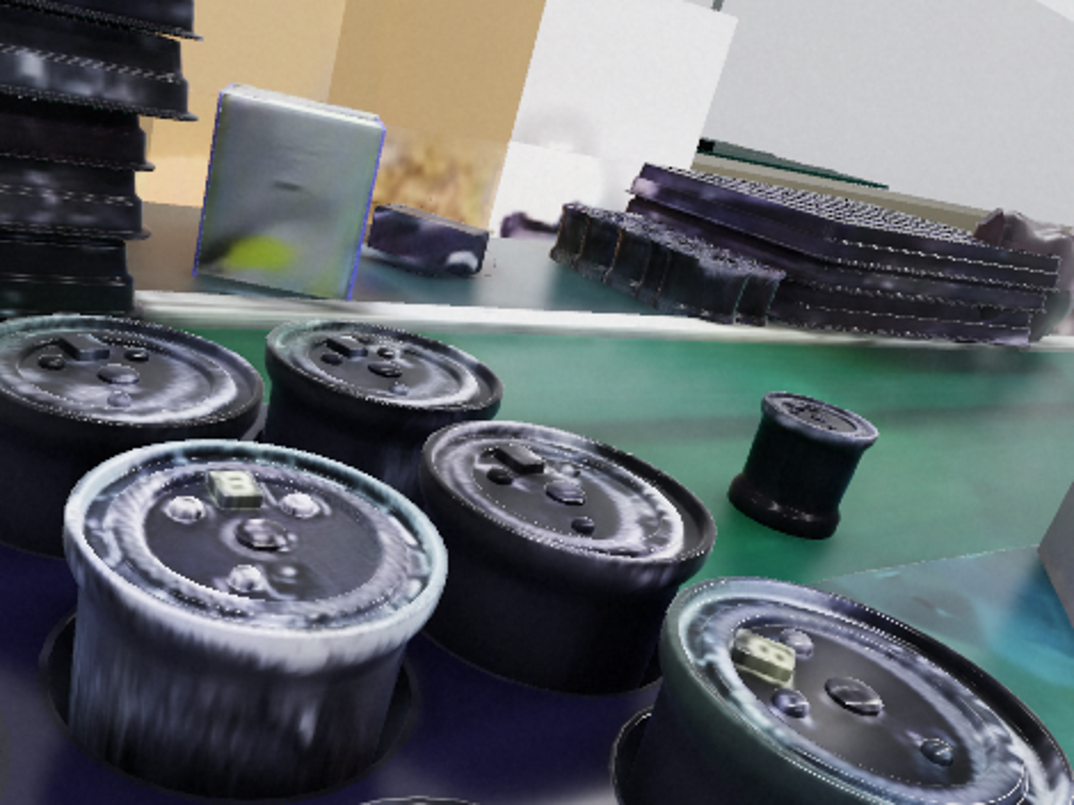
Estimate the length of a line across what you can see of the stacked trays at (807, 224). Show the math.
Actual size: about 61.4 cm
Edges: (631, 189), (1059, 274)
Apparent size = sqrt((1059 - 631)^2 + (274 - 189)^2) = 436 px
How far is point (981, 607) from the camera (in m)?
0.573
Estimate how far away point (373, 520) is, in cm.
20.0
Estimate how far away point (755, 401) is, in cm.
89.1
